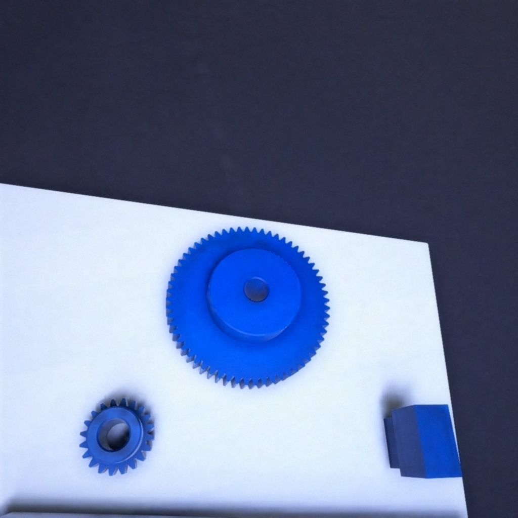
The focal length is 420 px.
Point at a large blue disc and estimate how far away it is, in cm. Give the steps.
Position in the image: (279, 332)
Opposite edges: (165, 308), (330, 308)
Apparent size = 330 − 165 = 165 px
Actual size ≈ 6.2 cm
Depth = focal length × actual size / apparent size = 420 × 6.2 / 165 = 15.8 cm
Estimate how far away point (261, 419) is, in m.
0.151
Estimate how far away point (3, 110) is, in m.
0.191
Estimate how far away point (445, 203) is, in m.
0.220
